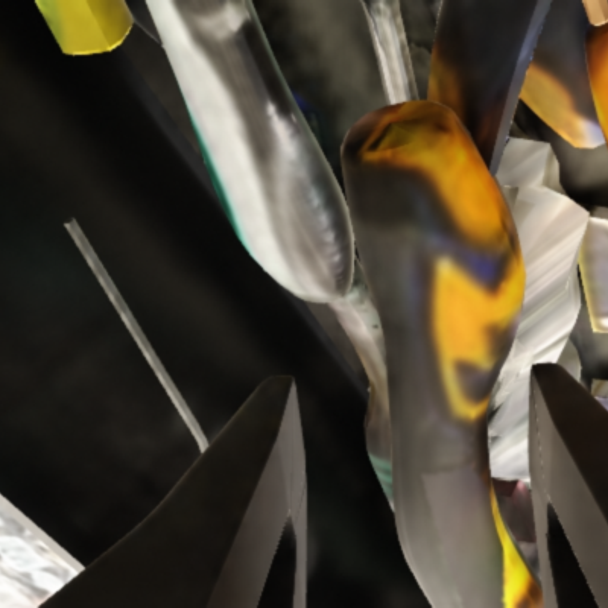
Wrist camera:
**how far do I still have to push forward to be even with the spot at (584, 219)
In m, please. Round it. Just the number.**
0.01

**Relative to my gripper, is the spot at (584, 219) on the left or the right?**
right

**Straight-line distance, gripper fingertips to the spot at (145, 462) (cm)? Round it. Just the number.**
4

